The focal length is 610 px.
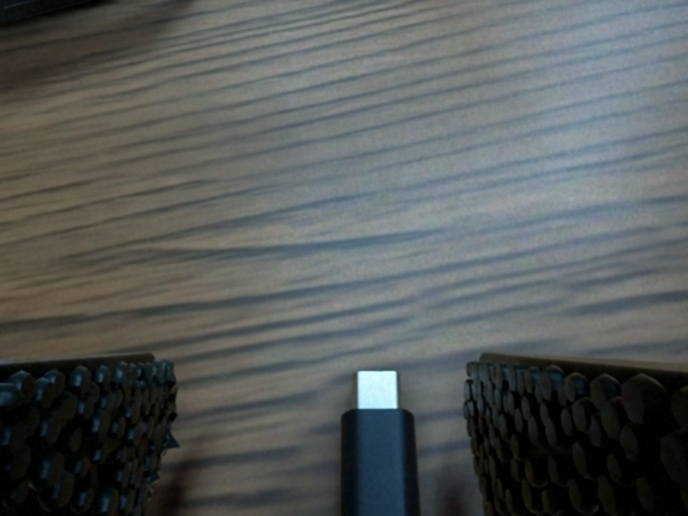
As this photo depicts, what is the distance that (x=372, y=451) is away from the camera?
3.62 inches

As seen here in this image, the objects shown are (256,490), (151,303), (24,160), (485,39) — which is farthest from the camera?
(485,39)

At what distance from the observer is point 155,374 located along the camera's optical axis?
0.075 m

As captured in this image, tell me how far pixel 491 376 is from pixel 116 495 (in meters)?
0.042

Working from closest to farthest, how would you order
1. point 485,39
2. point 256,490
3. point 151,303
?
point 256,490 → point 151,303 → point 485,39

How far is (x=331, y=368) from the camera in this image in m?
0.109

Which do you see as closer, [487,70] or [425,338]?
[425,338]

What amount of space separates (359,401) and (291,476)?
0.016 meters

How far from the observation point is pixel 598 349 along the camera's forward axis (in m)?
0.110

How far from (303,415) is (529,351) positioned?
0.138ft

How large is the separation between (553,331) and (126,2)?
0.542ft

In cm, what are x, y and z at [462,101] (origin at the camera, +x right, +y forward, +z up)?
(3.0, 15.6, 4.0)

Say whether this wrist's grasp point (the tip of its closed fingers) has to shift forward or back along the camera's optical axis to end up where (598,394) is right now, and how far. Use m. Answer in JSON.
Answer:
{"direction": "back", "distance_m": 0.040}

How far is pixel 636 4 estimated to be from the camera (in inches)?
7.21

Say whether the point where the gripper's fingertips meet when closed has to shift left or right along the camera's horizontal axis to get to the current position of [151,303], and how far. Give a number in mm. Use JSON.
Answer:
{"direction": "left", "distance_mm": 34}

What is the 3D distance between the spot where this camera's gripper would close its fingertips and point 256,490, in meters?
0.026

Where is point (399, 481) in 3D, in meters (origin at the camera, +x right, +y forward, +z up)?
(0.008, 0.089, -0.033)

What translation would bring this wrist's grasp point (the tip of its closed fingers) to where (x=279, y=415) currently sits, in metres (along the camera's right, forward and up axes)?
(-0.008, 0.024, -0.008)

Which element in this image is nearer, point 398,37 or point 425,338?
point 425,338

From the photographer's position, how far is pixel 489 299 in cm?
11.7

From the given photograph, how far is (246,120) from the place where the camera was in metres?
0.154

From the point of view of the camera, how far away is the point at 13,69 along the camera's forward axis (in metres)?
0.172

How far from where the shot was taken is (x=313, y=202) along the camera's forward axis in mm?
135

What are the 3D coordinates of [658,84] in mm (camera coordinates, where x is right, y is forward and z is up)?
(82, 158, 45)

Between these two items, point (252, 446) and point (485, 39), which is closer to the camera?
point (252, 446)
